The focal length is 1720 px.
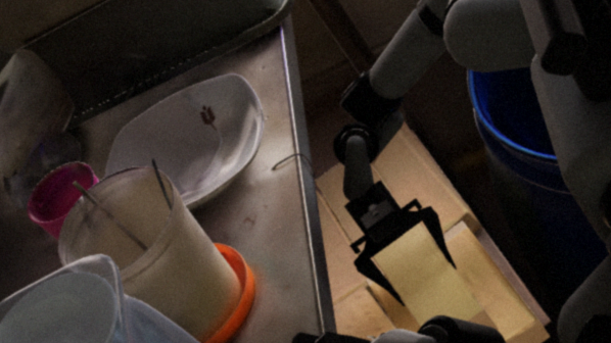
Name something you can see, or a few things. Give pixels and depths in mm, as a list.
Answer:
- crumpled bag [32,111]: 2013 mm

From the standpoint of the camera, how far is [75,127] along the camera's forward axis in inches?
84.20

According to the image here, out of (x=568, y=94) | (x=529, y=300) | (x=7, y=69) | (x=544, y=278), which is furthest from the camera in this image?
(x=544, y=278)

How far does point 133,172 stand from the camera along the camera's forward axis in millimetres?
1745

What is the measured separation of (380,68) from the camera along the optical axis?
2133 mm

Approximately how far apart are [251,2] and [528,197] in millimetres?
485

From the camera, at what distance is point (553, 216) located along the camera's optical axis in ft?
7.40

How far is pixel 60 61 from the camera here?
6.892 feet

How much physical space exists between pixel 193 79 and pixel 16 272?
31.4 centimetres

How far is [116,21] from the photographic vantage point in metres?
2.07

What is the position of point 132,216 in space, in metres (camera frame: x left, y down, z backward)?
(0.180, 0.047, -1.785)

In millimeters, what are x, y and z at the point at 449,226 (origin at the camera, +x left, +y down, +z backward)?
(-191, 73, -2302)

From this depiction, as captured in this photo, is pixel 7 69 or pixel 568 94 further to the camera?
pixel 7 69

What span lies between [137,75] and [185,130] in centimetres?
15.8

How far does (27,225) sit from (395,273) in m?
0.47

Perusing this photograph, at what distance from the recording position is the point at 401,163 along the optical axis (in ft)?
7.93

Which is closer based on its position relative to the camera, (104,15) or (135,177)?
(135,177)

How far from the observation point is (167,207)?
177.3 centimetres
